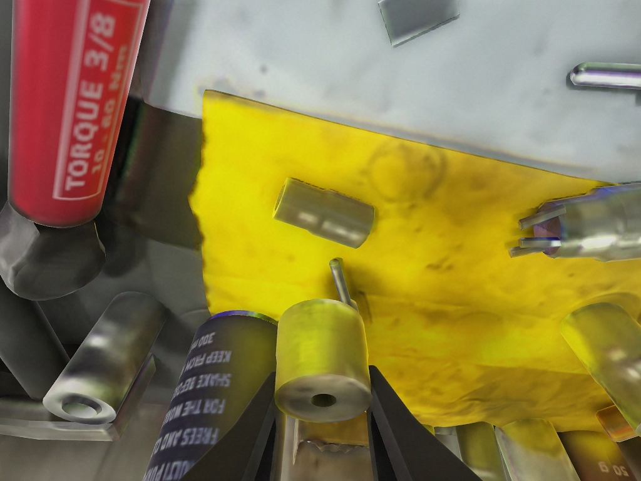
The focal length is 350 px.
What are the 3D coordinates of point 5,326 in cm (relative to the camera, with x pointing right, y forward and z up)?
(-14.6, 16.4, -4.0)

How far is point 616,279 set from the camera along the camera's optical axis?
0.17 meters

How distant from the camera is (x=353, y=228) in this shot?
0.448 feet

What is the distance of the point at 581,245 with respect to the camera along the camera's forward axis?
130 mm

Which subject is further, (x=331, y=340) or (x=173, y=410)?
(x=173, y=410)

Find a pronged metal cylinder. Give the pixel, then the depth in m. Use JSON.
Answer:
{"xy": [605, 220], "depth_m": 0.127}

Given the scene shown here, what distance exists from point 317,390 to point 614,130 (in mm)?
140

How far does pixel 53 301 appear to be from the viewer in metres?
0.20

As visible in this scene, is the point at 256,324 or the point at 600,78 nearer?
the point at 600,78

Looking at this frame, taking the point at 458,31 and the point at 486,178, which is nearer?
the point at 458,31

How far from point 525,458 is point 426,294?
17.3cm

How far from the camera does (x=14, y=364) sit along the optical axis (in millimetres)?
178

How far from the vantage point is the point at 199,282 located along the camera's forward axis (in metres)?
0.19

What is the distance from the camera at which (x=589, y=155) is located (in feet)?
0.44

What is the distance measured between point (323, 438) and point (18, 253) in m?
0.20

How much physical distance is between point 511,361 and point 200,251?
0.20 meters

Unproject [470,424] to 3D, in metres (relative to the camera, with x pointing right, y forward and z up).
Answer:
(0.116, 0.273, -0.143)

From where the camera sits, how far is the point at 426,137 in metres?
0.13

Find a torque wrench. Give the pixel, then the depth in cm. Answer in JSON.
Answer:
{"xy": [84, 47], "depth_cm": 8.9}
